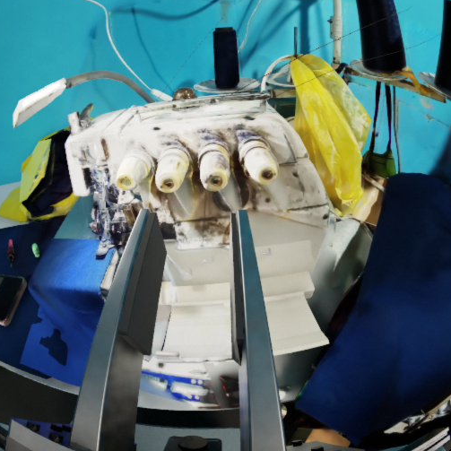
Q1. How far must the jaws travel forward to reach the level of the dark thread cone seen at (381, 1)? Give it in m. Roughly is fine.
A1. 0.27 meters

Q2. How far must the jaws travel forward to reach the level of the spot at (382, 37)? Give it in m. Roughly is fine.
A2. 0.28 meters

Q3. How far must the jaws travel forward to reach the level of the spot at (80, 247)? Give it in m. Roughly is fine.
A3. 0.06 meters

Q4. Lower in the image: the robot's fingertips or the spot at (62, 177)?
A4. the robot's fingertips

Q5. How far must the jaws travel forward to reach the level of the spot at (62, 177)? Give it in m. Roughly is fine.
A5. 0.27 meters

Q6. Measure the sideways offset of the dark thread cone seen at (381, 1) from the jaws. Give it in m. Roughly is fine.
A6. 0.25 meters to the right

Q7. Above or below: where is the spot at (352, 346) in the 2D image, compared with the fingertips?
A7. below

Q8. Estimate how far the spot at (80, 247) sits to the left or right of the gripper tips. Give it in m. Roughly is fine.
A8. 0.13 meters to the left

